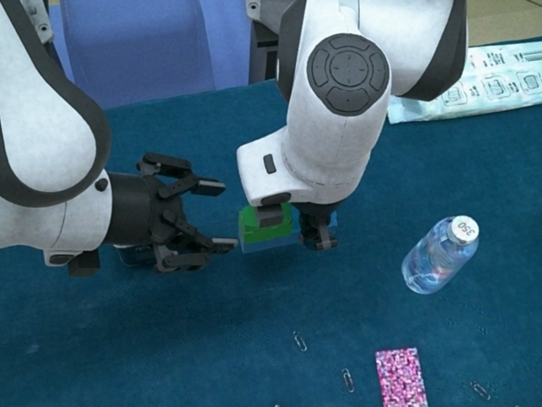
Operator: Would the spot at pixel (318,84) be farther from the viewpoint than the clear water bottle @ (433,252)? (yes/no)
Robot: no
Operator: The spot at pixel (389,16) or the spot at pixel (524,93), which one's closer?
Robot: spot at pixel (389,16)
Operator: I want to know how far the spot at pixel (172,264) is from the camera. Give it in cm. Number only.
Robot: 65.9
